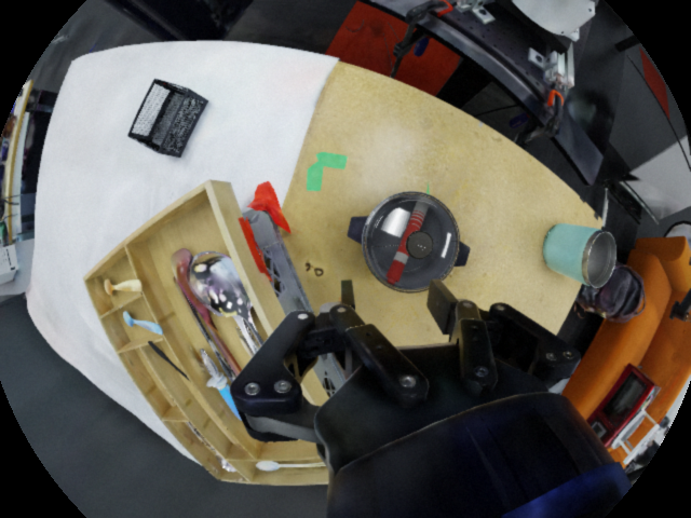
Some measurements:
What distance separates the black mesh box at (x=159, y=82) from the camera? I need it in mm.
272 millimeters
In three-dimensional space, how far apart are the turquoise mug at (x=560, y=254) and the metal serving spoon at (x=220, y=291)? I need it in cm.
47.6 centimeters
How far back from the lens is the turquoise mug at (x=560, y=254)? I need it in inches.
11.7 inches
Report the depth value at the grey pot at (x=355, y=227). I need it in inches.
12.0 inches
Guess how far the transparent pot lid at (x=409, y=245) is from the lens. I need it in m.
0.266 meters
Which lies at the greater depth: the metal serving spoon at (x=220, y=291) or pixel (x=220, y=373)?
Pixel (x=220, y=373)
